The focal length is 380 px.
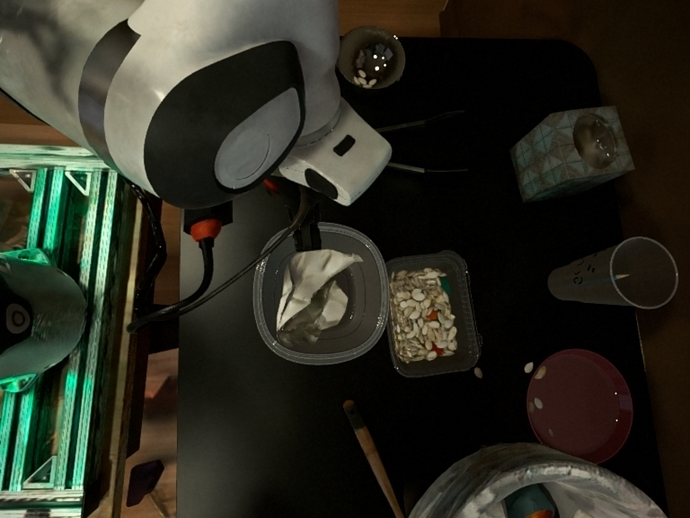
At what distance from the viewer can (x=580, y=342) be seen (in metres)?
0.68

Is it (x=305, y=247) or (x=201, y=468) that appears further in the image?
(x=201, y=468)

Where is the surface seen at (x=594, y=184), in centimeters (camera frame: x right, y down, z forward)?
(42.7, -12.7, 65.6)

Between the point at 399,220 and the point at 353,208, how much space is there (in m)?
0.09

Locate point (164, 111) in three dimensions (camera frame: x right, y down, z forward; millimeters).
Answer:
(-82, -67, 174)

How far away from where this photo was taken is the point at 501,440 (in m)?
0.64

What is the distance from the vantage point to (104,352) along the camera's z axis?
1.785 feet

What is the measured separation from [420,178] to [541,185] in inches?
7.88

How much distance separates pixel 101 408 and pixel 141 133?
509 mm

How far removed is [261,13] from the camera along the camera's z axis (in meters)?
0.19

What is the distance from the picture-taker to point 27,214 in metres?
0.58

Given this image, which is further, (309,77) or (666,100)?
(666,100)

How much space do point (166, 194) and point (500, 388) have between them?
0.63 m

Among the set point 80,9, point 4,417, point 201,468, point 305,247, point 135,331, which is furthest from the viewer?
point 201,468

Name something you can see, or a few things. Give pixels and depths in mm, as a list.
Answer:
- pink plate (591, 381): 663 mm
- patterned tissue box (544, 163): 621 mm
- tall plastic cup (596, 272): 548 mm
- crumpled tissue (304, 272): 521 mm
- shiny round bowl (361, 46): 702 mm
- wooden spoon (362, 433): 614 mm

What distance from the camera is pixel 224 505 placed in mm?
588

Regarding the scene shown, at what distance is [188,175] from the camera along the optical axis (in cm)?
19.4

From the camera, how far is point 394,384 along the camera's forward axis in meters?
0.64
